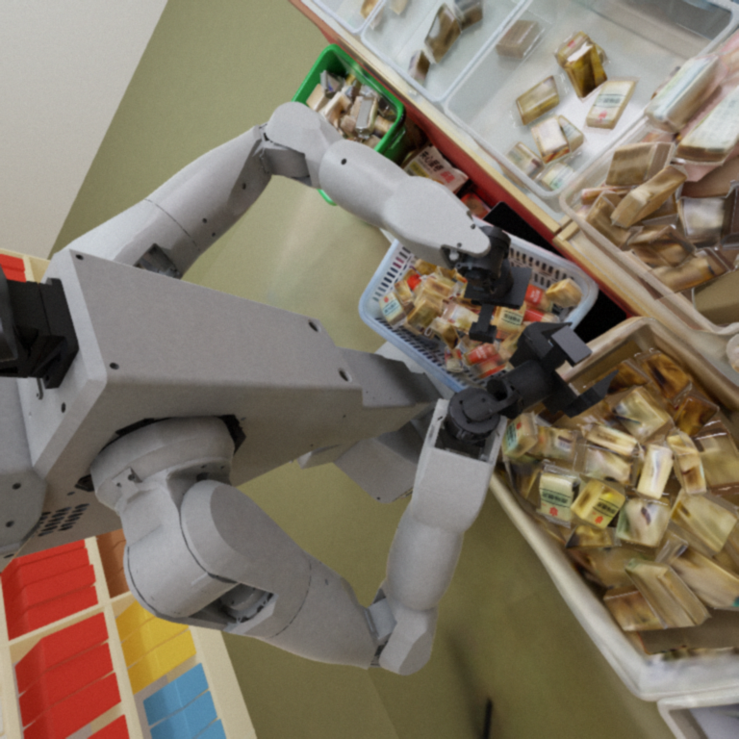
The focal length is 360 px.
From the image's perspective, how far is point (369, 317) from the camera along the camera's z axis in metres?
0.931

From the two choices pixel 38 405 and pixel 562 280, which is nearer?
pixel 38 405

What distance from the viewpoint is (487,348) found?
824 mm

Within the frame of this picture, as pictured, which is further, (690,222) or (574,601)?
(574,601)

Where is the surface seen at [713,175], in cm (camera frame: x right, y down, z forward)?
(43.8, -24.7, 46.3)

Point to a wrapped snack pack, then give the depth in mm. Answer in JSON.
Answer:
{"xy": [649, 248], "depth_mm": 481}

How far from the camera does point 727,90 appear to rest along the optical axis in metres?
0.451

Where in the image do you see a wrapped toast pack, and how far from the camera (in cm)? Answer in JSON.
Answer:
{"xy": [642, 205], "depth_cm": 45.3}

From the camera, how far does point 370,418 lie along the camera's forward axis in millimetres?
834

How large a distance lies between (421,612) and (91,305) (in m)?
0.606

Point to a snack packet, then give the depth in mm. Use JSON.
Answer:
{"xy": [367, 101], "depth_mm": 942}

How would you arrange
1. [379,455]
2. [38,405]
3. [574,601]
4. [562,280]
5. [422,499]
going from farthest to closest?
[379,455]
[562,280]
[574,601]
[422,499]
[38,405]

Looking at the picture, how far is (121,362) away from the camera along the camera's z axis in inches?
13.25

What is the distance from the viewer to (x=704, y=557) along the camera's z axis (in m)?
0.516

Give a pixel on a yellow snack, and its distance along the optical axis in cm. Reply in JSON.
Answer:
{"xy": [600, 497], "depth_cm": 55.5}

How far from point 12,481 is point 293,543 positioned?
0.305 metres

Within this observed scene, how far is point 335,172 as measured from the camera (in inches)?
23.35

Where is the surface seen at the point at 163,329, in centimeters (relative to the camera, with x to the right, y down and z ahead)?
(-22.9, -4.4, 40.2)

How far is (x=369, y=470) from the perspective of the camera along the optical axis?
1.175m

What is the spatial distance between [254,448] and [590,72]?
2.883 feet

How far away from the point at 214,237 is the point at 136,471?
0.421m
